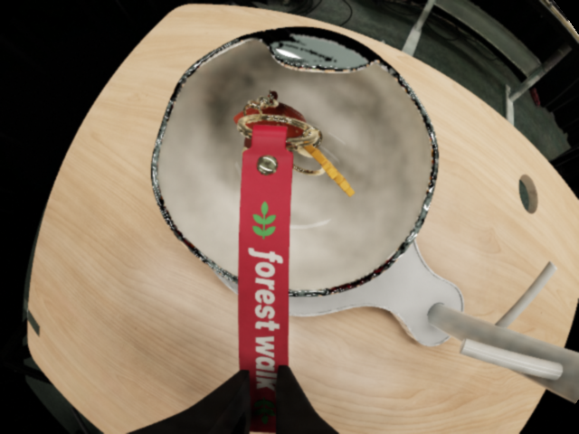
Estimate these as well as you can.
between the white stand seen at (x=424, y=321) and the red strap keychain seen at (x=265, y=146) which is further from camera the white stand
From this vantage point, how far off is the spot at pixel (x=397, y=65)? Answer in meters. About 0.20m from the camera.
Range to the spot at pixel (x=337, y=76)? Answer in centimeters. Maybe 12cm.
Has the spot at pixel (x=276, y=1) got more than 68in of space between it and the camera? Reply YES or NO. NO
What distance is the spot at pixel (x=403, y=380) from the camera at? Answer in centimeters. Estimated at 16cm.
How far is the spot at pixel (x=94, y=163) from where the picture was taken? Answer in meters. Roughly 0.19m from the viewpoint.
